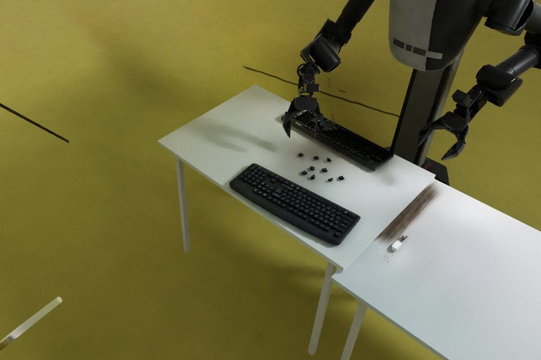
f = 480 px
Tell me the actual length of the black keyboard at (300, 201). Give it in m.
0.45
